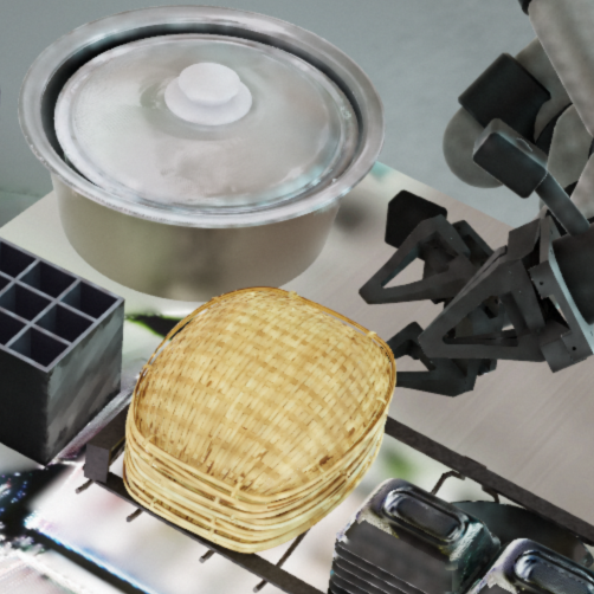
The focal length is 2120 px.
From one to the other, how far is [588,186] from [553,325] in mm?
264

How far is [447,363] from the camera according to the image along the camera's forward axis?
155.0cm

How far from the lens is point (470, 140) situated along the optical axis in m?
1.867

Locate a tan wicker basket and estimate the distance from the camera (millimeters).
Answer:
(299,344), 1404 millimeters

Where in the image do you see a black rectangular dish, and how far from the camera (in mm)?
(432, 560), 1330 mm

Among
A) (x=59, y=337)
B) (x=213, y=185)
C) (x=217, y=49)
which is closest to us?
(x=59, y=337)

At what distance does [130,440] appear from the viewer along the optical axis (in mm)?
1388

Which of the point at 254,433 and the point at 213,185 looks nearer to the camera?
the point at 254,433

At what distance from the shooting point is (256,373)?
4.527 feet

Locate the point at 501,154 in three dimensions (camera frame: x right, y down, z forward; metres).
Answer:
(0.121, -0.084, 1.255)

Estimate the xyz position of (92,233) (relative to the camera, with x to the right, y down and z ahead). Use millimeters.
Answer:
(-154, -48, 1595)

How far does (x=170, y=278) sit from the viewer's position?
62.68 inches

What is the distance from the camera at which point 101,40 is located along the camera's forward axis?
1.693 meters

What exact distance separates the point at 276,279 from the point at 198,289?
0.063 m

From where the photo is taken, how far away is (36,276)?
4.948 ft

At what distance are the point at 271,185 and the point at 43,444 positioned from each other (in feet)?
0.861

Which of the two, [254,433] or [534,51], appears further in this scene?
[534,51]

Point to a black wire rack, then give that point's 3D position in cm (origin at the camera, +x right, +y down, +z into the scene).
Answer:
[111, 441], at (-12.3, 9.7, 141.1)

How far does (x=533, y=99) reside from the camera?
184.8 cm
